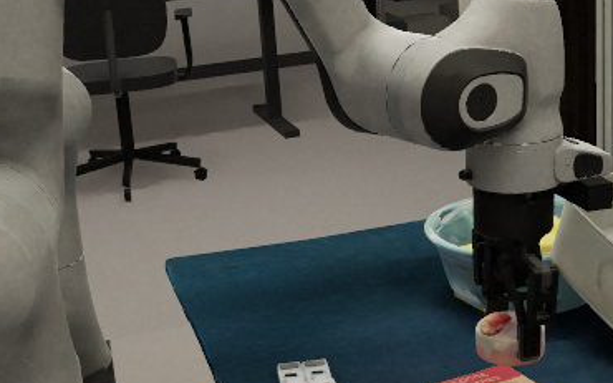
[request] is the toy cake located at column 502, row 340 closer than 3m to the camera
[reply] yes
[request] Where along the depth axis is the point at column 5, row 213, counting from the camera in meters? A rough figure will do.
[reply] around 0.75m
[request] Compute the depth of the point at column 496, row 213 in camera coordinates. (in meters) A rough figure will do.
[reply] around 1.08m
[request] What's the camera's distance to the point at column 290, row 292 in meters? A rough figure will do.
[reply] around 1.59m
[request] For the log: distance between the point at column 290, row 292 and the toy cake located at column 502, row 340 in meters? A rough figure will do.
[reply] around 0.52m
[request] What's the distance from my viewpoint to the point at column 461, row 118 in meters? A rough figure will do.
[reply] around 0.98m
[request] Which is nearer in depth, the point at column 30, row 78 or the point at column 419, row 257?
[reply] the point at column 30, row 78
